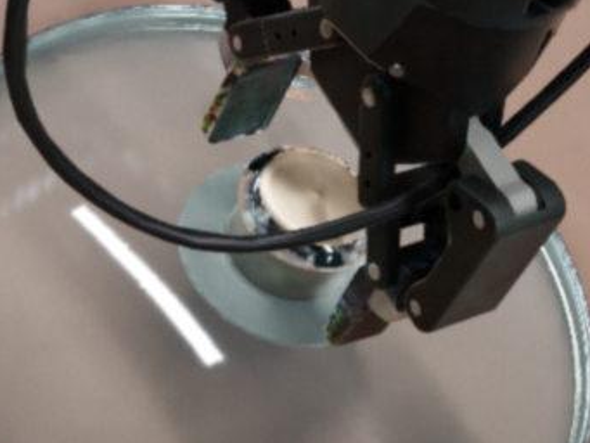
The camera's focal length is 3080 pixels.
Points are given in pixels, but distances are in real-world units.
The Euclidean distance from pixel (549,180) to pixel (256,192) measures 116 mm.
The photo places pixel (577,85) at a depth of 1119 mm.
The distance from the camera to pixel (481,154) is 873 mm.
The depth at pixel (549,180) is 875 mm.
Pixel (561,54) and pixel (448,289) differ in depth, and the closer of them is pixel (448,289).
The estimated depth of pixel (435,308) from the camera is 893 mm.
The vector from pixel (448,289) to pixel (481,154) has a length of 41 mm.
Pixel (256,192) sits 955 mm from the camera.
